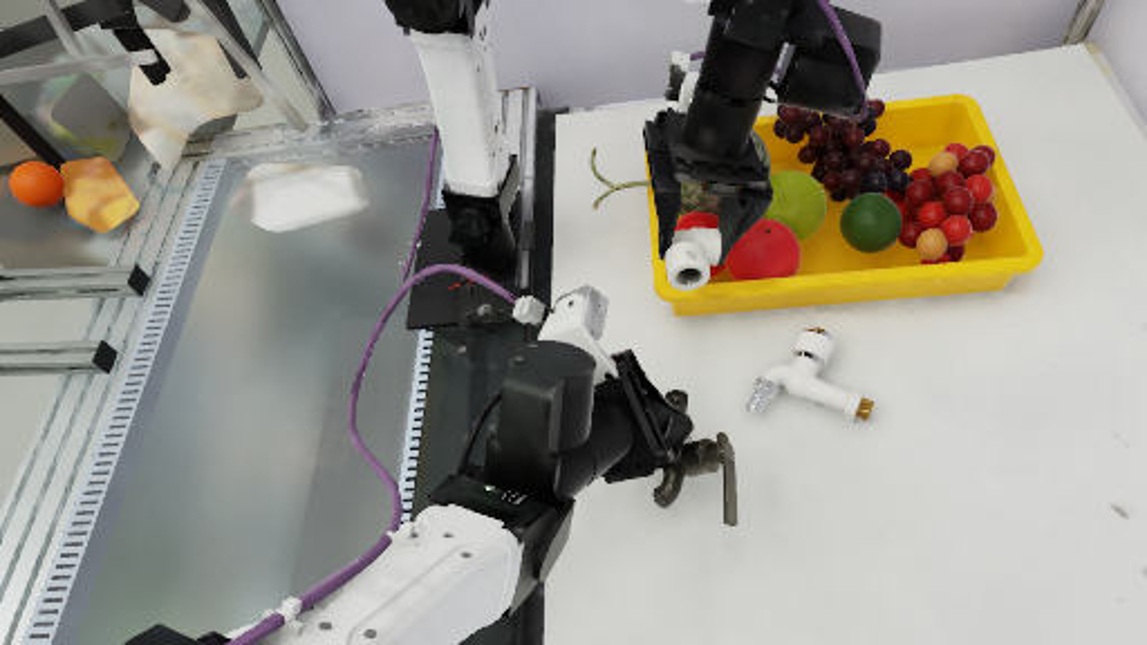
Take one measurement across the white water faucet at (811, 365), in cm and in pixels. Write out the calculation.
Physical size ≈ 7.2 cm
Endpoints: (810, 398), (813, 326)
Size in pixels = sqrt((813 - 810)^2 + (398 - 326)^2) = 72 px
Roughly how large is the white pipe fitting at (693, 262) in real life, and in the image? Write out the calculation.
Physical size ≈ 5.5 cm
Endpoints: (693, 228), (693, 288)
Size in pixels = 288 - 228 = 60 px
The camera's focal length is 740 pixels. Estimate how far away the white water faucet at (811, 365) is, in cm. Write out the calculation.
Distance = focal length * physical size / size in pixels = 740 * 7.2 / 72 = 74.0 cm
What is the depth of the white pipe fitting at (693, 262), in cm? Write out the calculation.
Distance = focal length * physical size / size in pixels = 740 * 5.5 / 60 = 67.8 cm
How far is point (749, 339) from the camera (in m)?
0.78
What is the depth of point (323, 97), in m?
1.07
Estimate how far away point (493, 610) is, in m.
0.41
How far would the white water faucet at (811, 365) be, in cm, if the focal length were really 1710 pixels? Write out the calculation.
Distance = focal length * physical size / size in pixels = 1710 * 7.2 / 72 = 171.0 cm
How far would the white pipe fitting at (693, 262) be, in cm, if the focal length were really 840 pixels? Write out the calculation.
Distance = focal length * physical size / size in pixels = 840 * 5.5 / 60 = 77.0 cm
